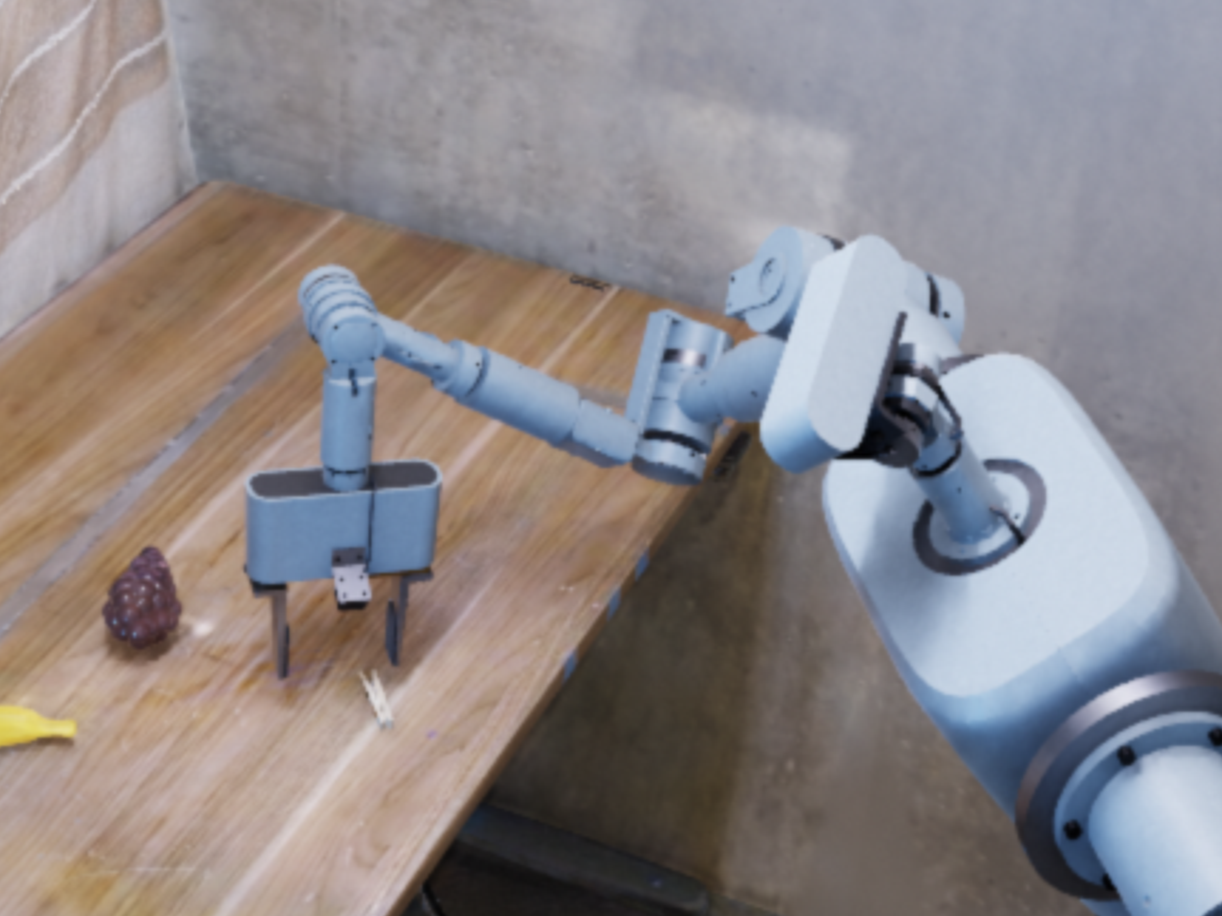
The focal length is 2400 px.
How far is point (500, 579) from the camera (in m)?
2.259
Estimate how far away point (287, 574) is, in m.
1.984
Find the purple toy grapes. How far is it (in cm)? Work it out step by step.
Position in the image: (146, 622)
Endpoints: (114, 640), (172, 572)
Span in pixels = √((172 - 114)² + (640 - 572)²) = 89 px
Physical span ≈ 7.9 cm
Depth = focal length · physical span / span in pixels = 2400 · 7.9 / 89 = 213.0 cm
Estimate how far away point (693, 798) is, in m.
3.080
